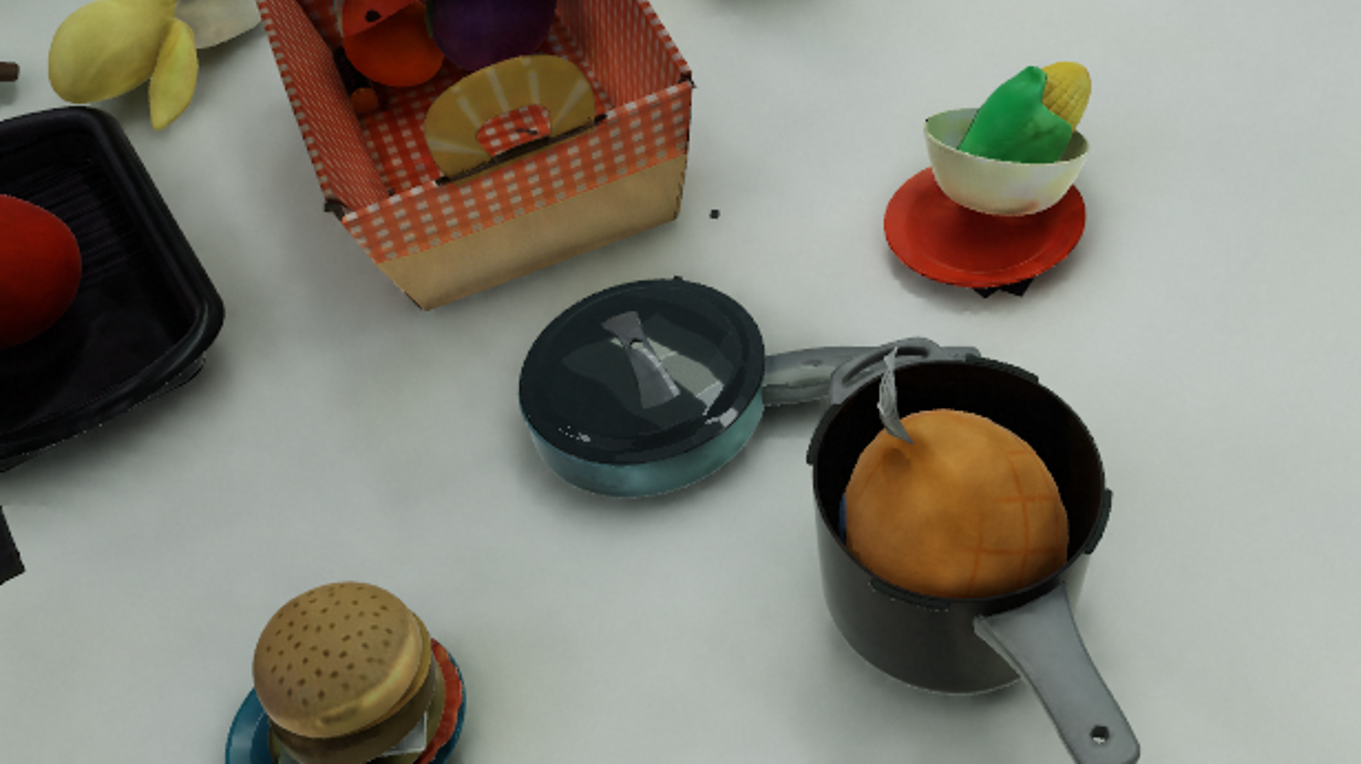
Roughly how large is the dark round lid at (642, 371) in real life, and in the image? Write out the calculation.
Physical size ≈ 11.2 cm
Opposite edges: (521, 402), (761, 342)
Size in the image = √((761 − 521)² + (402 − 342)²) = 247 px
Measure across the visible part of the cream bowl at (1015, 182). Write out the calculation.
Physical size ≈ 7.2 cm
Opposite edges: (926, 148), (1073, 181)
Size in the image = √((1073 − 926)² + (181 − 148)²) = 151 px
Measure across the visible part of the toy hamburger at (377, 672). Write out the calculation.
Physical size ≈ 8.2 cm
Opposite edges: (251, 672), (457, 672)
Size in the image = 457 − 251 = 206 px
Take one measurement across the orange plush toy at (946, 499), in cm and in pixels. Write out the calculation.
Physical size ≈ 7.2 cm
Opposite edges: (887, 580), (1000, 426)
Size in the image = √((1000 − 887)² + (580 − 426)²) = 191 px
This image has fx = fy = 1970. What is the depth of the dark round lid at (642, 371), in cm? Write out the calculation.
Distance from the camera = focal length × physical size / size in the image = 1970 × 11.2 / 247 = 89.3 cm
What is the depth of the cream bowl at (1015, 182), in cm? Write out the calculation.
Distance from the camera = focal length × physical size / size in the image = 1970 × 7.2 / 151 = 93.9 cm
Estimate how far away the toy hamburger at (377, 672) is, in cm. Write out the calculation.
Distance from the camera = focal length × physical size / size in the image = 1970 × 8.2 / 206 = 78.4 cm
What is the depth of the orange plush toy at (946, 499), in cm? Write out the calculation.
Distance from the camera = focal length × physical size / size in the image = 1970 × 7.2 / 191 = 74.3 cm
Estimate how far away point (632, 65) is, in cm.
100.7
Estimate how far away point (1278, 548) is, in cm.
82.5
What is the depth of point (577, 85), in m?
0.91
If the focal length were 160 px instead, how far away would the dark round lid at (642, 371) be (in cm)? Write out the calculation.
Distance from the camera = focal length × physical size / size in the image = 160 × 11.2 / 247 = 7.3 cm
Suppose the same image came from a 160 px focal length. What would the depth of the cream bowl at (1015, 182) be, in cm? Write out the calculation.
Distance from the camera = focal length × physical size / size in the image = 160 × 7.2 / 151 = 7.6 cm
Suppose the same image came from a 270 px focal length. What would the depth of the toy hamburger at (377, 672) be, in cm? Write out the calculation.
Distance from the camera = focal length × physical size / size in the image = 270 × 8.2 / 206 = 10.7 cm
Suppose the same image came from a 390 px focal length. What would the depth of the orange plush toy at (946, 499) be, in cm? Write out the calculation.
Distance from the camera = focal length × physical size / size in the image = 390 × 7.2 / 191 = 14.7 cm
